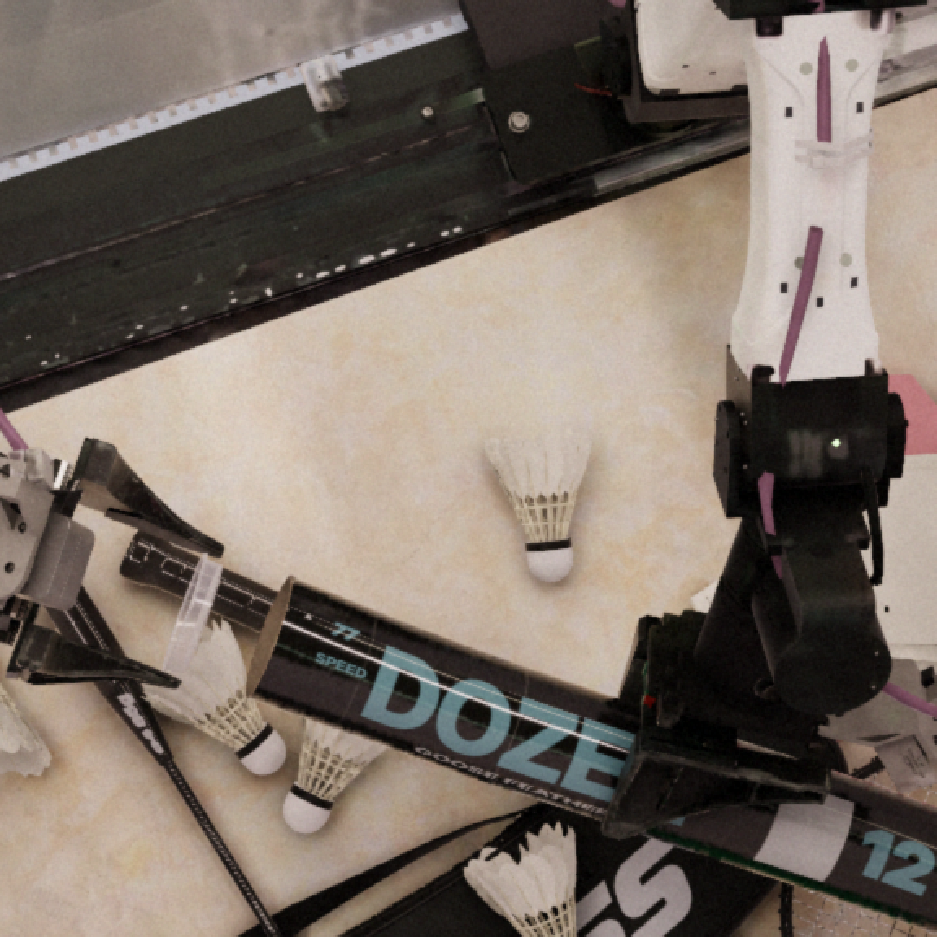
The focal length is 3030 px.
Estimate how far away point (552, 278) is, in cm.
180.9
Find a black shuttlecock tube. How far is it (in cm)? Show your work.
Pixel: (396, 684)
Endpoints: (421, 759), (464, 644)
Apparent size = √((464 − 421)² + (759 − 644)²) = 123 px
Real size ≈ 6.4 cm
Depth = focal length × real size ÷ apparent size = 3030 × 6.4 ÷ 123 = 157.7 cm
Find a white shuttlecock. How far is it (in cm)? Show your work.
Pixel: (536, 875)
Endpoints: (467, 879), (575, 879)
Apparent size = 575 − 467 = 108 px
Real size ≈ 6.0 cm
Depth = focal length × real size ÷ apparent size = 3030 × 6.0 ÷ 108 = 168.3 cm
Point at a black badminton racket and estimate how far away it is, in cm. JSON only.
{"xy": [150, 737], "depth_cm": 172.1}
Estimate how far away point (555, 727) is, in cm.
157.6
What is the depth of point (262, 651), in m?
1.617
